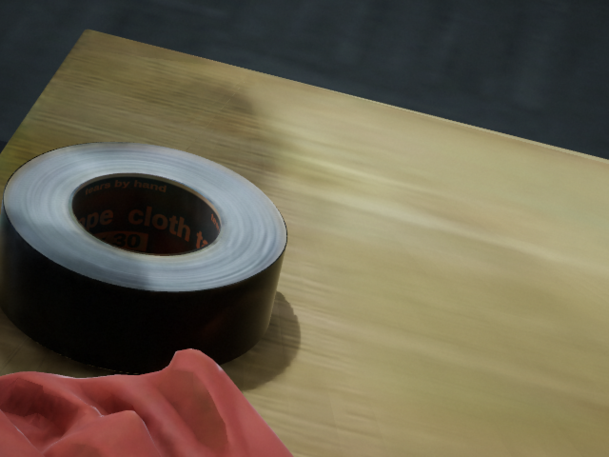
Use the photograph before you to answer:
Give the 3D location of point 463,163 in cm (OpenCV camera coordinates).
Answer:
(9.5, -3.9, 143.2)

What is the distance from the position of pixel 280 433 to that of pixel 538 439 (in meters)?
0.133

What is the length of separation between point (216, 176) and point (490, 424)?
0.650ft

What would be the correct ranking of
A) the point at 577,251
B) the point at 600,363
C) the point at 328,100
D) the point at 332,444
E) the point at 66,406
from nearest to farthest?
the point at 66,406, the point at 332,444, the point at 600,363, the point at 577,251, the point at 328,100

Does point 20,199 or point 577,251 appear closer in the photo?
point 20,199

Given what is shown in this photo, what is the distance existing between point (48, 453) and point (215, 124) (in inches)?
17.47

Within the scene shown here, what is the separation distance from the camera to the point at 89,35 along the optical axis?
1488mm

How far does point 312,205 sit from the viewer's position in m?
1.358

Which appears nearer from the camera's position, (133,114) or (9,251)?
(9,251)

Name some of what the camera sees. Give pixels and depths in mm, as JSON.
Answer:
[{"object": "grey tape roll", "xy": [132, 279], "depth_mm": 1166}]

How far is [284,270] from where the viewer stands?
1.292 meters

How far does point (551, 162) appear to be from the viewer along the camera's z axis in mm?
1453

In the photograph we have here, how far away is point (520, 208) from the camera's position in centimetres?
139.7

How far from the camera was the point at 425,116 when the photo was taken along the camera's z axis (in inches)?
58.08

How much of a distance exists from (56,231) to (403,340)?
0.195m

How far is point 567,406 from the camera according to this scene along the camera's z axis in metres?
1.228

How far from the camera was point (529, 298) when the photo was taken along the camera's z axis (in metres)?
1.312

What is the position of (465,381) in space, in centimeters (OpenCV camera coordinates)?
(8.3, 7.8, 123.1)
